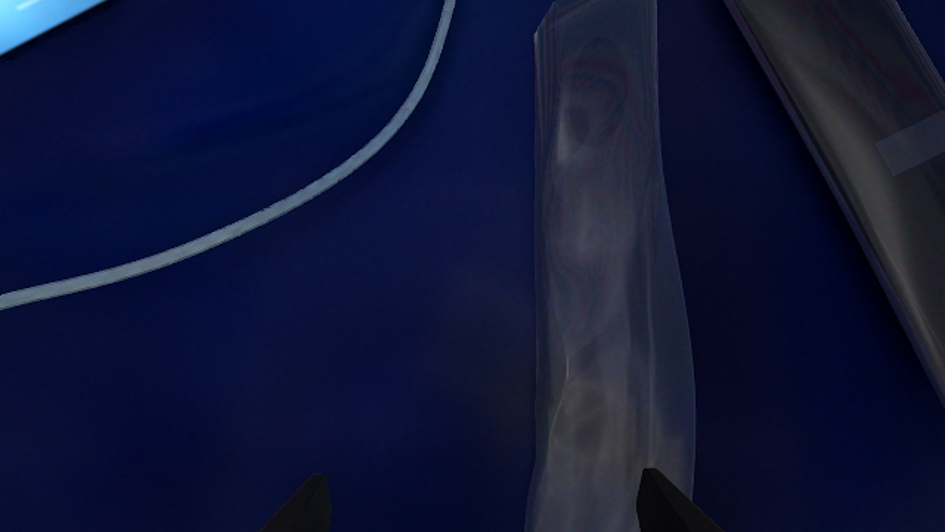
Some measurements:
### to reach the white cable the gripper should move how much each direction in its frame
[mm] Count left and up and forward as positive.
(+76, +48, +43)

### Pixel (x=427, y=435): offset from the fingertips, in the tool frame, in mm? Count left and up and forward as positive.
(+18, -28, +45)

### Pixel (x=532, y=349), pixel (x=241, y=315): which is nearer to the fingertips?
pixel (x=532, y=349)

